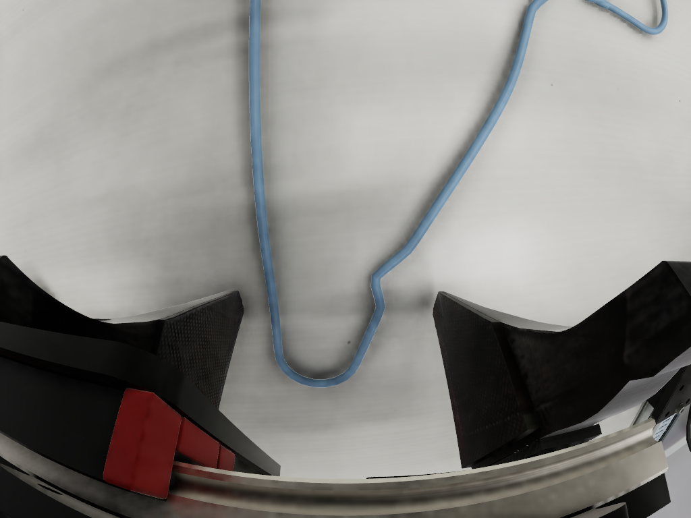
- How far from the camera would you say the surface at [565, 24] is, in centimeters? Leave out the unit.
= 10.3
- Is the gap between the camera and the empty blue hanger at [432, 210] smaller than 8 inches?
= yes
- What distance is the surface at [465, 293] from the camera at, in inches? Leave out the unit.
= 5.9
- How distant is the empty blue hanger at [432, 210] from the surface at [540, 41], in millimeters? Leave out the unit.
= 96
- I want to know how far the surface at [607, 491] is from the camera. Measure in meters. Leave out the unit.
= 0.017
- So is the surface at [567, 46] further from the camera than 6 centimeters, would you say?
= yes
